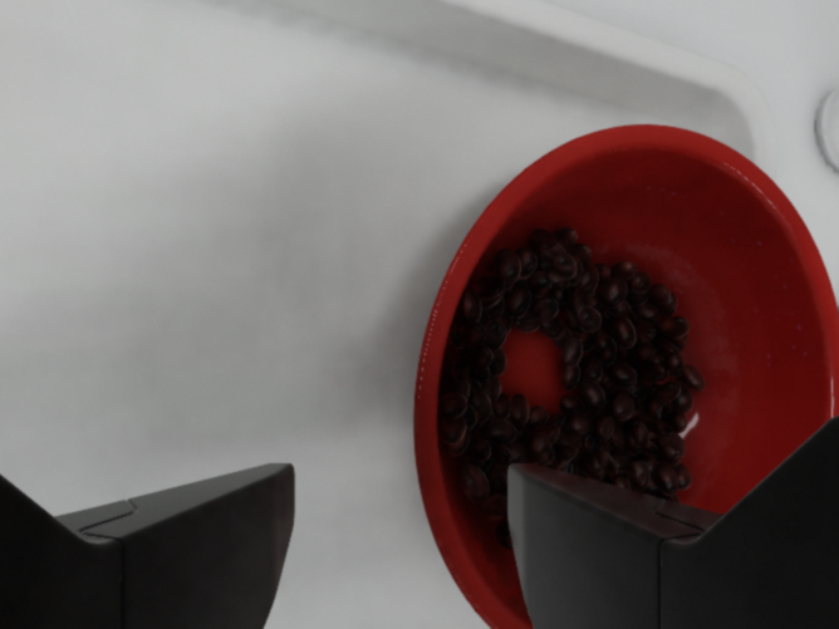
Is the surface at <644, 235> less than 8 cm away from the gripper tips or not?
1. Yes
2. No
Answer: 2
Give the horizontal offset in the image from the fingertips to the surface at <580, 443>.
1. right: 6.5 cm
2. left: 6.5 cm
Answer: 1
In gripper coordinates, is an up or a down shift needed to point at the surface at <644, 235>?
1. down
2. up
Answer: 2
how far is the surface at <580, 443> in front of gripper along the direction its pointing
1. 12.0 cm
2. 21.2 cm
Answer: 1
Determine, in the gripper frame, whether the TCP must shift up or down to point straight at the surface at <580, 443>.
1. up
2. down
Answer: 2
